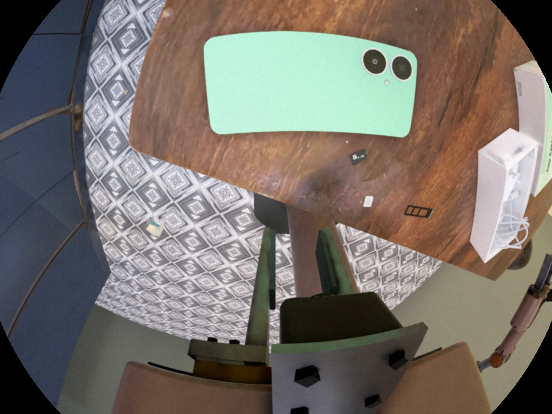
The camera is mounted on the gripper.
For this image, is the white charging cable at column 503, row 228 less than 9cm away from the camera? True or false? False
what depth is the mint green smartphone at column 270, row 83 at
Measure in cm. 12.8cm
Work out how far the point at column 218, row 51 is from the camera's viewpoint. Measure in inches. 4.4in
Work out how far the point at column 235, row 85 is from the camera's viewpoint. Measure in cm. 12.8cm
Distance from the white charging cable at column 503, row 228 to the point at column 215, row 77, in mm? 462mm
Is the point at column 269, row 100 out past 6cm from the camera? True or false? True
